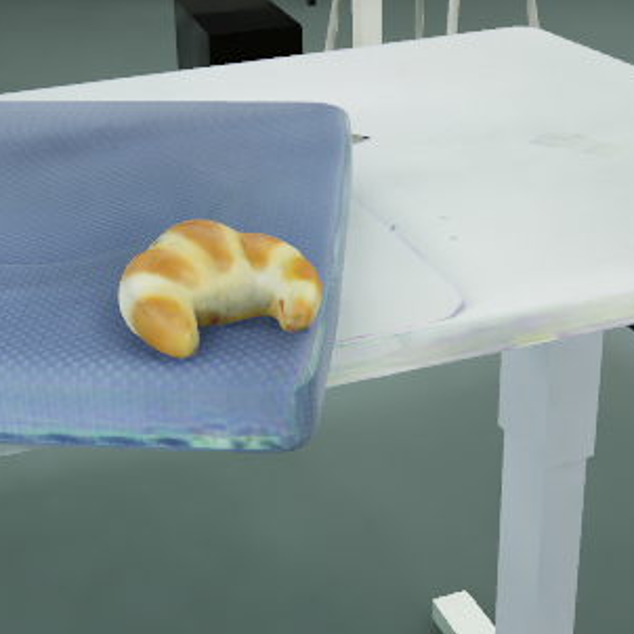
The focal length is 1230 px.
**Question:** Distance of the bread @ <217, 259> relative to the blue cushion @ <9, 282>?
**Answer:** 127 mm or so.

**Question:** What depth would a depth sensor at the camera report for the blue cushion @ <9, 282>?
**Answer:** The blue cushion @ <9, 282> sits about 647 mm away.

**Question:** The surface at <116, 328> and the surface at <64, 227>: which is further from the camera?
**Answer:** The surface at <64, 227> is the more distant one.

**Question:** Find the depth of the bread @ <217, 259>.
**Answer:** Its depth is about 596 mm.

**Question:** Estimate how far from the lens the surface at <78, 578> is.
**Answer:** Around 1768 mm.

